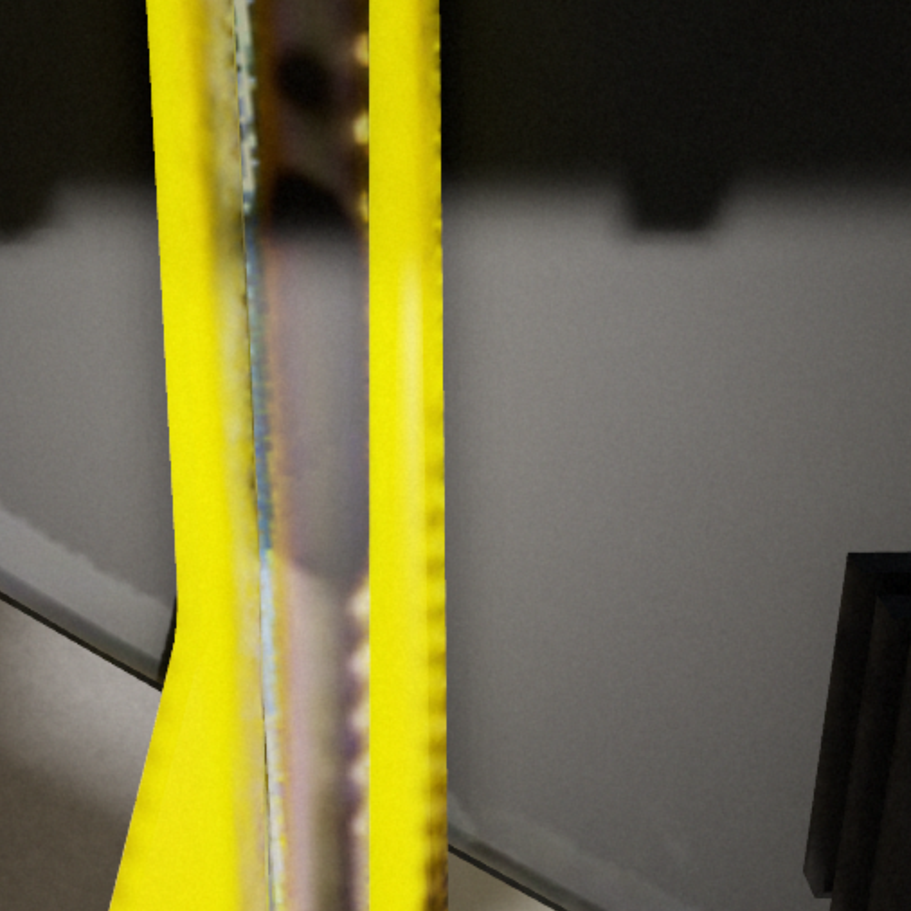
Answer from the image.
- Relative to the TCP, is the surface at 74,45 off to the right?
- No.
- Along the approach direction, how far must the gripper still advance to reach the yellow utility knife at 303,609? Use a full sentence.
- To be level with the yellow utility knife, the gripper must still advance 5.4 cm.
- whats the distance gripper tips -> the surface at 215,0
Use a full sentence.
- The gap between the jaw tips and the surface at 215,0 is about 5.7 cm.
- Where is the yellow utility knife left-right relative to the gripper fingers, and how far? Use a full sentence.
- To be in line with the yellow utility knife, the fingertips should slide 0.4 cm to the left.
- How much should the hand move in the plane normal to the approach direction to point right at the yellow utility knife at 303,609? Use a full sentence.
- To line the gripper up with the yellow utility knife at 303,609 in its own frame, it should move 0.4 cm to the left and 2.2 cm down.
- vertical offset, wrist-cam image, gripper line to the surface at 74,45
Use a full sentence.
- Measured in the wrist cam image, the surface at 74,45's vertical distance from the end effector's aim line is 2.1 cm up.
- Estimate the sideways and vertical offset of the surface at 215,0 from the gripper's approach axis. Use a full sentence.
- The sideways and vertical offset from the gripper's axis to the surface at 215,0 is 0.9 cm to the left and 2.5 cm up.
